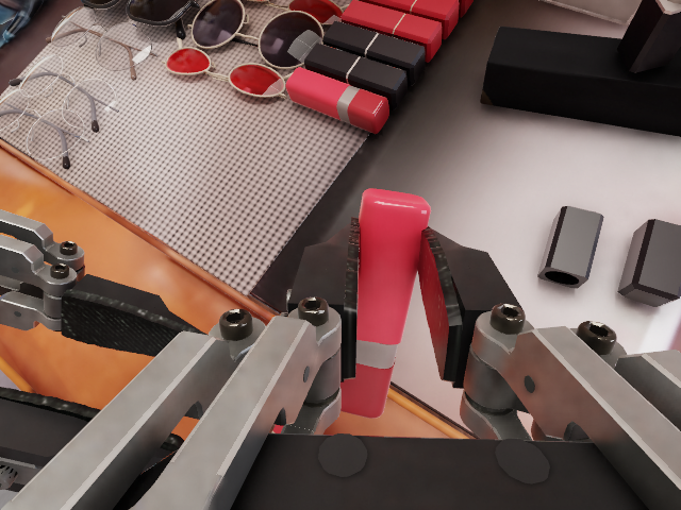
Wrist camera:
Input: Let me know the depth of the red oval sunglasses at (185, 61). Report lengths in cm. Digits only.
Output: 34.0
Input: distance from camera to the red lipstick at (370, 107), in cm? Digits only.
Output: 26.8
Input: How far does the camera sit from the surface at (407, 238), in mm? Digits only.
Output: 118
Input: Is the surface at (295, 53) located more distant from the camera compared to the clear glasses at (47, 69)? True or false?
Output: False.
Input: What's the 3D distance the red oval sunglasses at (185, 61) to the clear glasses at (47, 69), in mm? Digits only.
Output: 145
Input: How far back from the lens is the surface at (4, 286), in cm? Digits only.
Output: 15.4
